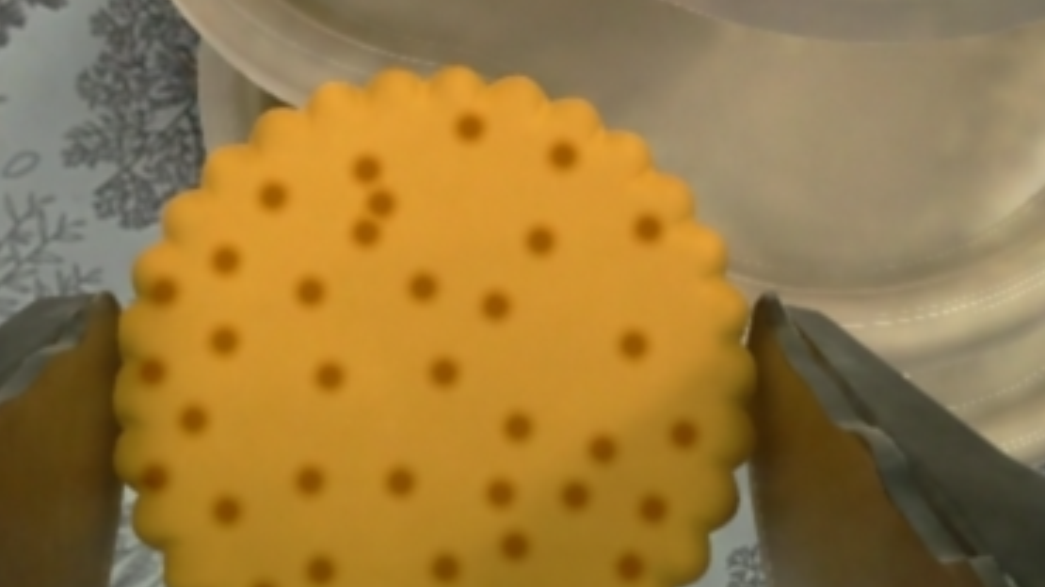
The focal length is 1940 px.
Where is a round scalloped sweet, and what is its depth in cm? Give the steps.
Location: (478, 328)
Edge pixels: (112, 393), (754, 393)
Size in pixels = 754 − 112 = 642 px
Real size ≈ 4.7 cm
Distance = focal length × real size / size in pixels = 1940 × 4.7 / 642 = 14.2 cm
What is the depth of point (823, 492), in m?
0.123
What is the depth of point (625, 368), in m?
0.142
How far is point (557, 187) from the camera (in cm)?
14.5
